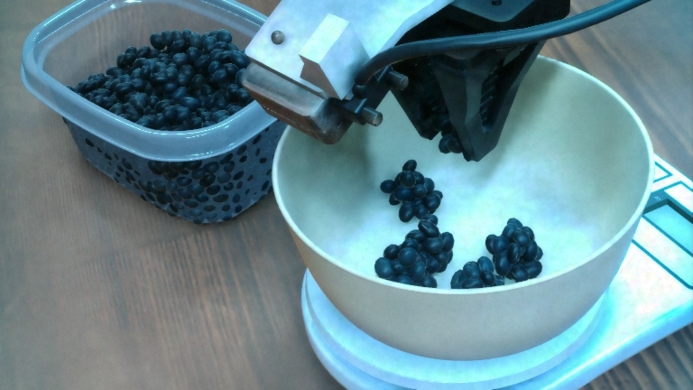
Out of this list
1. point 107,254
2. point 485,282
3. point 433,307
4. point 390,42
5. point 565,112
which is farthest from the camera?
point 107,254

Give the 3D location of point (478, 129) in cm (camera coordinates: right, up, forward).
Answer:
(5.7, 2.8, 55.8)

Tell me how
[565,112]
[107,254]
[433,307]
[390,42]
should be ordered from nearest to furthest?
[390,42] → [433,307] → [565,112] → [107,254]

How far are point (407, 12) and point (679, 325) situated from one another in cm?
22.4

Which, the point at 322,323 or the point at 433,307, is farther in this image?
the point at 322,323

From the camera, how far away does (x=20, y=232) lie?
2.348 ft

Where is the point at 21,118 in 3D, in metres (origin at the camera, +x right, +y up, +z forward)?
(-0.200, 0.047, 0.795)

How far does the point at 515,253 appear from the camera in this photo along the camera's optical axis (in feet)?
1.913

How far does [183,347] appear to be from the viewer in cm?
64.1

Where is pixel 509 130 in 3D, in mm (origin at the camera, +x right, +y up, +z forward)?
(82, 32, 645)

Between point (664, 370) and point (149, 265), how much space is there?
0.888ft

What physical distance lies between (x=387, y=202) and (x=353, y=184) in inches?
0.82

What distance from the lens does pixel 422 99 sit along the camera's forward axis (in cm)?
57.3

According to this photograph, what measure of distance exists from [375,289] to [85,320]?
0.203 m

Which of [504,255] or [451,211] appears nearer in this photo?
[504,255]

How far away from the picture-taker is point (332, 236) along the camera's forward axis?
0.622 meters

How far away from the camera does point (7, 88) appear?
2.689ft

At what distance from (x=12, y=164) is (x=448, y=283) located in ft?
0.976

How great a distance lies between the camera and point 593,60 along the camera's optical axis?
2.592 ft

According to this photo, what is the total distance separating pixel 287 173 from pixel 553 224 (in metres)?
0.135

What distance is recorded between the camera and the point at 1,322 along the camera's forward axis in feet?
2.180

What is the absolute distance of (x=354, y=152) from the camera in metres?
0.638

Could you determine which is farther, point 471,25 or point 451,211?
point 451,211
